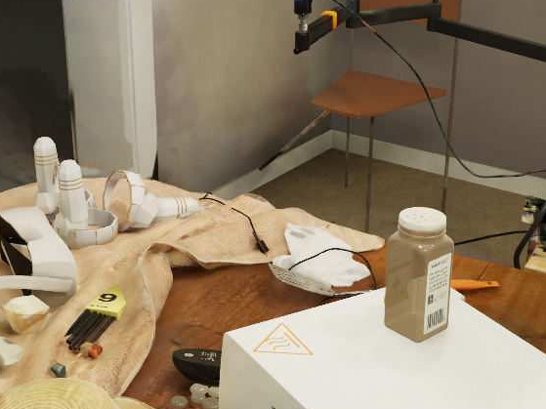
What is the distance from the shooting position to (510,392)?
0.78m

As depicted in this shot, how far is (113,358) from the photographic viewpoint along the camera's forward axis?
3.814ft

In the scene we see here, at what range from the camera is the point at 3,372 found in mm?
1147

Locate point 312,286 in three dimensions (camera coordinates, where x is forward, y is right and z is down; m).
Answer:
(1.318, 0.051, 0.107)

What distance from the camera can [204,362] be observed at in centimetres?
110.8

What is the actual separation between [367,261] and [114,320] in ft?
1.21

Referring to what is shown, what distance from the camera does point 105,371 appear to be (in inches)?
45.19

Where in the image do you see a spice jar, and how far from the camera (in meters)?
(419, 264), 0.811 meters

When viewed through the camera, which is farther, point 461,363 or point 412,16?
point 412,16

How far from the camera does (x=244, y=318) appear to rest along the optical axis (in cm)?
127.1

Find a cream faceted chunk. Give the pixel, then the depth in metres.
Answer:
(33, 315), 1.208 metres

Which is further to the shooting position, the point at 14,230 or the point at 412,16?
the point at 412,16

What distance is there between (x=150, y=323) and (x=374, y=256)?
0.39 m

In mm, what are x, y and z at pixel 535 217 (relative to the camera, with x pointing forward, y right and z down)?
(1495, 391, 19)

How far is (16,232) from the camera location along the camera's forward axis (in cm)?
132.0

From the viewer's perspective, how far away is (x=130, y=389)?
112.5cm

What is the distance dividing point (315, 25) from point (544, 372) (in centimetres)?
93.8

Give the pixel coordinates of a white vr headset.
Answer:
(57, 284)

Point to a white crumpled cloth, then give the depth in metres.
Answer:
[346,272], 1.382 metres

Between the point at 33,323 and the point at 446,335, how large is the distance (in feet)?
1.86

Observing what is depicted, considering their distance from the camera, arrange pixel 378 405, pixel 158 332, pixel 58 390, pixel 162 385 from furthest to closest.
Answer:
pixel 158 332 > pixel 162 385 > pixel 58 390 > pixel 378 405
